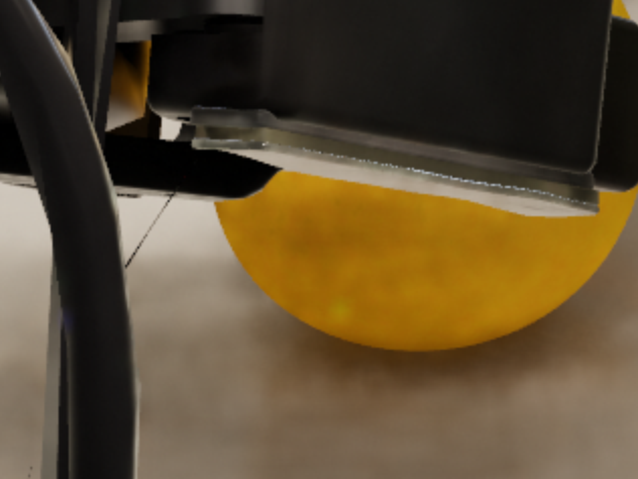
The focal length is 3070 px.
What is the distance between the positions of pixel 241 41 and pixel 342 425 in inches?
5.62

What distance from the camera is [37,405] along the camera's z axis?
1.421 feet

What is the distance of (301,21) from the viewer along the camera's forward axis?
28.4 cm

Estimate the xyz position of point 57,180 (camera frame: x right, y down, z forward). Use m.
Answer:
(-0.019, -0.004, 0.218)

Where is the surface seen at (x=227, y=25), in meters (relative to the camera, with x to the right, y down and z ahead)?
(-0.009, -0.020, 0.286)

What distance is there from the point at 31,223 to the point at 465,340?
92 millimetres

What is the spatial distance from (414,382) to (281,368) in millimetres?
20

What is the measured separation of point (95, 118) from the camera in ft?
0.83

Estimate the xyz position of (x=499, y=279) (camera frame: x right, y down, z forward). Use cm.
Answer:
(2.4, 0.5, 41.4)

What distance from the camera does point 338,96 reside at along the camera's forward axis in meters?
0.29

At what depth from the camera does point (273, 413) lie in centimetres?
42.4

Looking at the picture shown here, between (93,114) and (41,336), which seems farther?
(41,336)

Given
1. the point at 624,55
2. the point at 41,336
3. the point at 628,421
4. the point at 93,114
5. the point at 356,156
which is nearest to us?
the point at 93,114

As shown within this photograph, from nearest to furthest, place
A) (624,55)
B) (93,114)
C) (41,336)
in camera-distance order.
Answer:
(93,114) < (624,55) < (41,336)

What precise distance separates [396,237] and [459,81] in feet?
0.35

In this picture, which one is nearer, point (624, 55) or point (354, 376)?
point (624, 55)

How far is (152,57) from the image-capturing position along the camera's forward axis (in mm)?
298

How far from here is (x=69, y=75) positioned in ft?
0.72

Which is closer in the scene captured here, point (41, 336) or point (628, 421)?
point (628, 421)

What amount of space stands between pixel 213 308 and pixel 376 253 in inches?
2.02

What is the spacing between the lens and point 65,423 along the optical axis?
0.795 feet

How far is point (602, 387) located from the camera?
421mm
